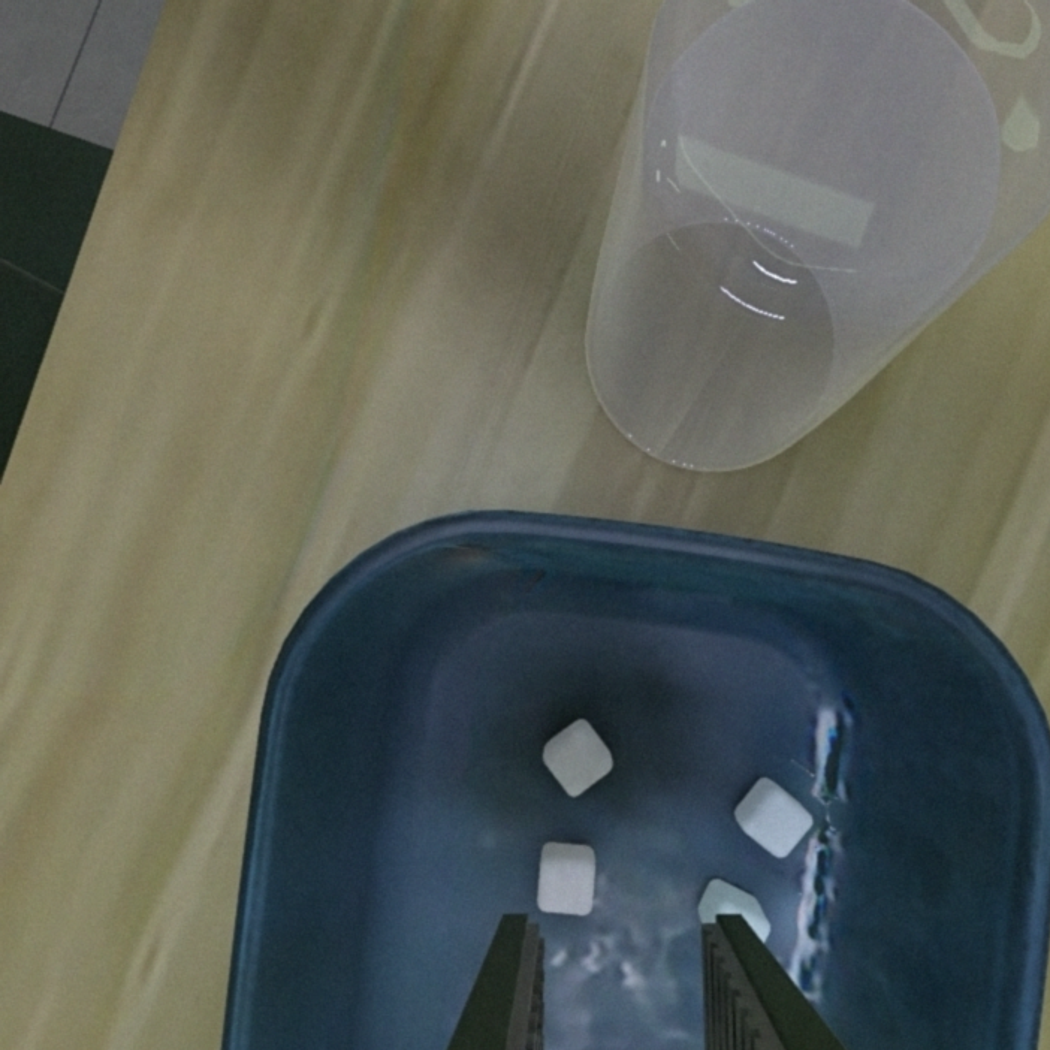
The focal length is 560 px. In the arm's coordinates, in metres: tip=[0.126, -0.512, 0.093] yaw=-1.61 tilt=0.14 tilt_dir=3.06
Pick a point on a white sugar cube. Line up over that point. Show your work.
White sugar cube: at (575, 750)
Going straight down, the gripper lands at: (603, 801)
Offset right in the picture: about -0.009 m
Offset up in the picture: about 0.020 m
Picture right, in the arm's axes = (cos(yaw), sin(yaw)) = (cos(-1.61), sin(-1.61)) = (-0.039, -0.999)
Picture up, in the arm's axes = (-sin(yaw), cos(yaw)) = (0.999, -0.039)
Move = offset right * picture right + offset up * picture up = -0.009 * (-0.039, -0.999) + 0.020 * (0.999, -0.039) = (0.020, 0.008) m
New position = tip + move = (0.126, -0.512) + (0.020, 0.008) = (0.146, -0.504) m
Length of the move = sqrt(0.020^2 + 0.008^2) = 0.022 m
Lined up before moving (within 0.02 m)? 0.022 >= 0.02, so no
